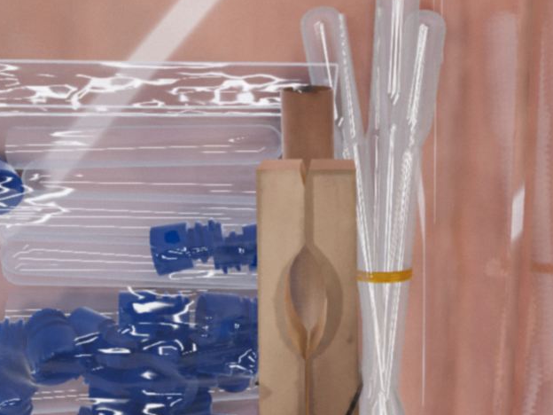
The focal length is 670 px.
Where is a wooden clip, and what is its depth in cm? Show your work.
Location: (299, 212)
Edges: (256, 379), (362, 379)
Apparent size = 362 - 256 = 106 px
True size ≈ 1.8 cm
Distance = focal length * true size / apparent size = 670 * 1.8 / 106 = 11.4 cm
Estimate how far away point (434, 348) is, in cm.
21.5
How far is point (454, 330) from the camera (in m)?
0.21
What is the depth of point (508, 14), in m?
0.17
